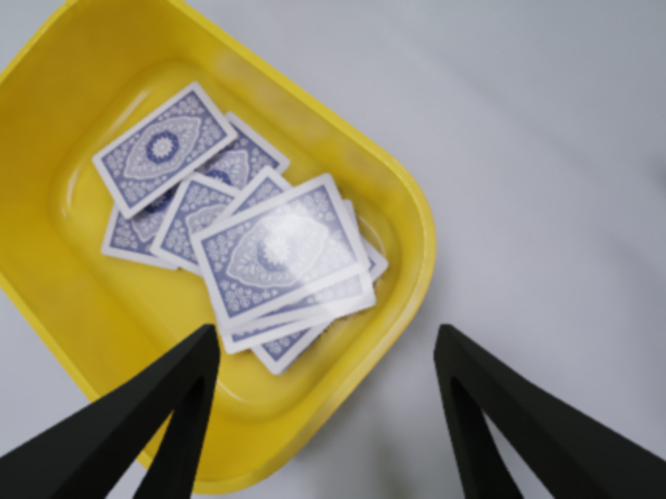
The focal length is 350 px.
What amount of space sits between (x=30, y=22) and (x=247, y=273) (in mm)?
283

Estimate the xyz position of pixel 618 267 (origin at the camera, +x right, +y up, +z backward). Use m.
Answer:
(0.144, -0.009, -0.180)

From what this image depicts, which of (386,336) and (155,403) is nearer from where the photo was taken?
(155,403)

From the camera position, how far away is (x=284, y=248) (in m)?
0.188

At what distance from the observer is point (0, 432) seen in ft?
0.727

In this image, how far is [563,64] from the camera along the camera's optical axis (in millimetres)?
199

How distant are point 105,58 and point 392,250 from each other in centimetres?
21.0

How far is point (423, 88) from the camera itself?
0.210 metres

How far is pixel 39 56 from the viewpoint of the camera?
0.190m

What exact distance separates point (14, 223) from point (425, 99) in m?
0.253

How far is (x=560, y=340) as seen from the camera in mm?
179

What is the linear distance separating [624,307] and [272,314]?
0.178m

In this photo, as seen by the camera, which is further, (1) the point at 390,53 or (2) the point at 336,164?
(1) the point at 390,53

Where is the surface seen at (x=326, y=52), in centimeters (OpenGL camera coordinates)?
(-0.4, 12.6, -22.4)

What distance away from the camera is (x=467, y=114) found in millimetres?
204

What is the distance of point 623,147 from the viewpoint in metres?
0.188

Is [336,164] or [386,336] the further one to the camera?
[336,164]
